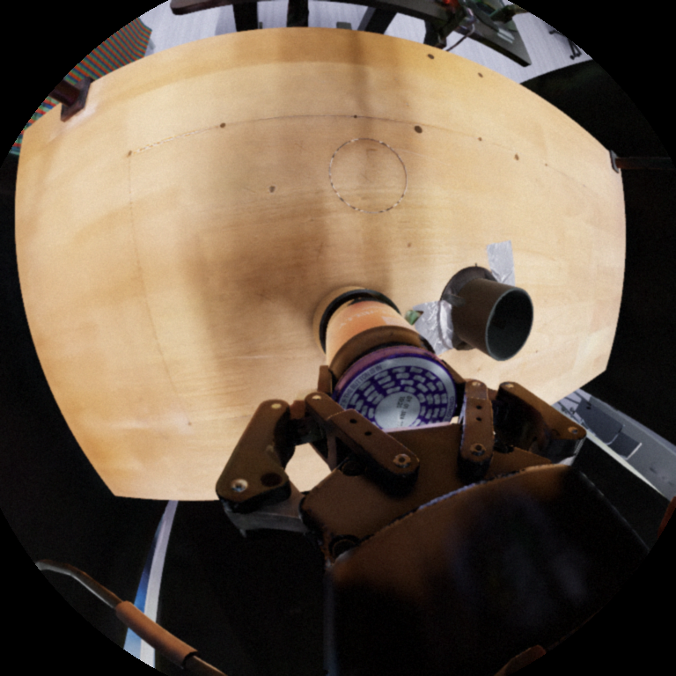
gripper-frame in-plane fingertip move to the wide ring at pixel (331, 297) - left 1.2 inches, then up 1.5 inches
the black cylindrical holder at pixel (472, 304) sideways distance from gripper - right 4.4 inches
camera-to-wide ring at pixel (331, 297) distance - 9.1 inches
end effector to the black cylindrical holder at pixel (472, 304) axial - 3.0 inches
